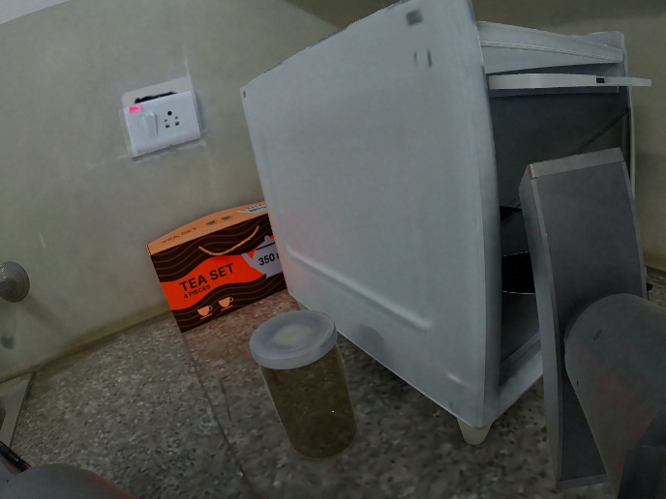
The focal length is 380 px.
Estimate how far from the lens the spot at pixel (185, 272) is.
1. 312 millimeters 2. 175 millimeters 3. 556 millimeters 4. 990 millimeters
3.
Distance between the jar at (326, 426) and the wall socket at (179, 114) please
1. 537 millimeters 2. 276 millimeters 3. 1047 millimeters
1.
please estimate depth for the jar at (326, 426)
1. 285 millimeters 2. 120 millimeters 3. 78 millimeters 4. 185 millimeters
1.
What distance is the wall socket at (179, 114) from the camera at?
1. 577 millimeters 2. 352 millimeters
1.
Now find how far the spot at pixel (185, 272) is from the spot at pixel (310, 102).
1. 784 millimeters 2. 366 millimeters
2.
